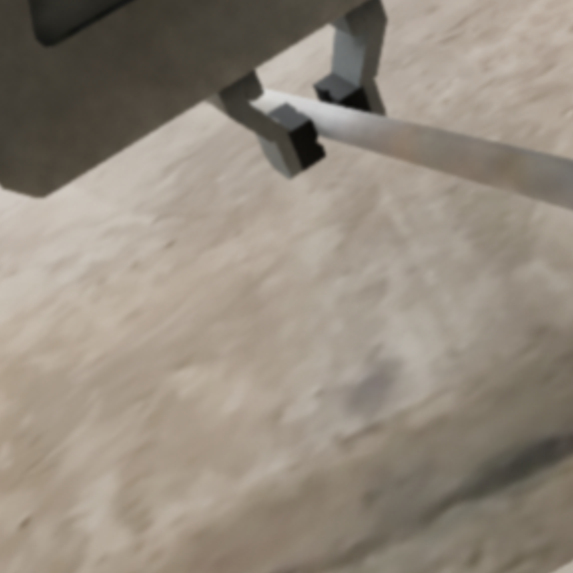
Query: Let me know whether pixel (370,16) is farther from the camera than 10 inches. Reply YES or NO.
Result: YES.
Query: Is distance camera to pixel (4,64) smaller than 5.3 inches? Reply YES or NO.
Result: NO.
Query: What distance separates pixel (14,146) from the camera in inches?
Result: Roughly 12.9 inches from the viewpoint.
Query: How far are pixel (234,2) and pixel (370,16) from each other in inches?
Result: Approximately 2.1 inches.
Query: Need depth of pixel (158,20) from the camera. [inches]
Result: Depth: 13.0 inches.
